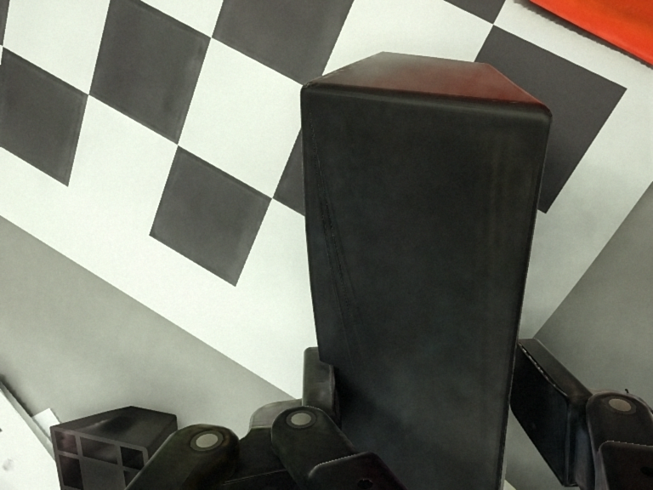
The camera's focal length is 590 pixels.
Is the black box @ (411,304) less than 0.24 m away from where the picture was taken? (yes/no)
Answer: Yes
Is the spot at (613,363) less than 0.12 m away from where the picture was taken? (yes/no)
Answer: No
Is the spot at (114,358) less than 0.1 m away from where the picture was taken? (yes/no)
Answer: No
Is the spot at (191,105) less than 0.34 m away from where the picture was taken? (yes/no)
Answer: Yes
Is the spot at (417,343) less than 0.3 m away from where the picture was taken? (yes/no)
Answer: Yes
